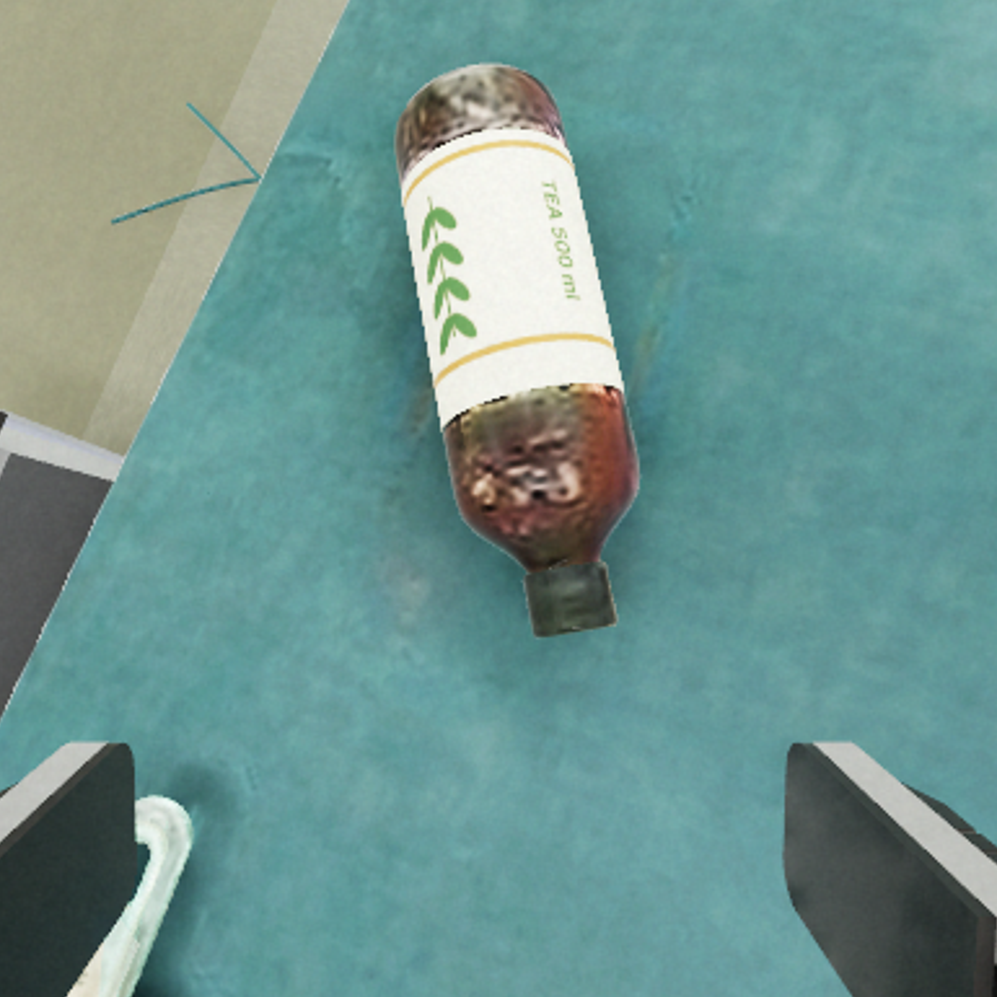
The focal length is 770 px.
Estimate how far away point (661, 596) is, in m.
0.28
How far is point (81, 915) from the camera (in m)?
0.09
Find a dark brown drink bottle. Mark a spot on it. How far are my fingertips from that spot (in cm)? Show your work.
Where the fingertips would meet: at (460, 791), depth ~ 10.7 cm
Dark brown drink bottle: at (498, 374), depth ~ 24.3 cm
Forward = object depth - fingertip depth = 24.3 - 10.7 = 13.6 cm
Right of the fingertips ~ 1.1 cm
Down from the fingertips ~ -7.5 cm
Distance = sqrt(forward**2 + right**2 + down**2) = sqrt(13.6**2 + 1.1**2 + (-7.5)**2) = 15.6 cm
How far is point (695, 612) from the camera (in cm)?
28.1
